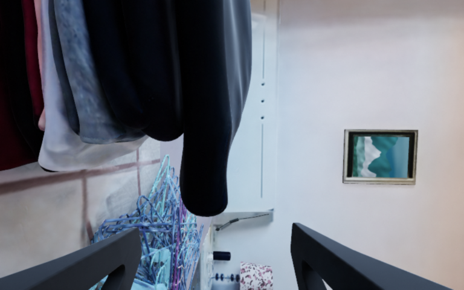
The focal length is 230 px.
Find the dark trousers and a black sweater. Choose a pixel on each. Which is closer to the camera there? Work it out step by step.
Dark trousers: pixel (116, 70), depth ~ 12.7 cm
Black sweater: pixel (228, 74), depth ~ 16.9 cm
Compare the depths: 12.7 < 16.9
Answer: dark trousers
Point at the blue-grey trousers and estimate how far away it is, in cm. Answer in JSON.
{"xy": [72, 39], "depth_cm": 12.6}
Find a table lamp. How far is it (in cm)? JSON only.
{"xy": [262, 272], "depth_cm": 169.4}
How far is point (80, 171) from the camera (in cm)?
32.4
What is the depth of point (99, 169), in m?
0.37
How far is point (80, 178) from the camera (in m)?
0.33
